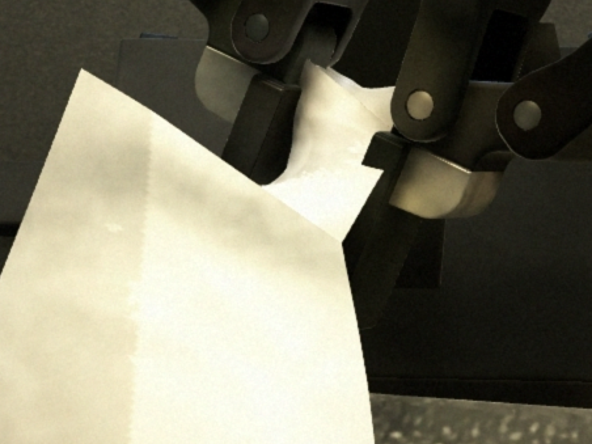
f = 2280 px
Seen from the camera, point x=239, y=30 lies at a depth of 0.405 metres.
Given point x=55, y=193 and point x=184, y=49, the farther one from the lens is point x=184, y=49.
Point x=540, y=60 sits 0.414 metres from the camera.
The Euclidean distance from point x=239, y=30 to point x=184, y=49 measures 1.325 metres.
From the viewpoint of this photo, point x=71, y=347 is 0.361 metres away.
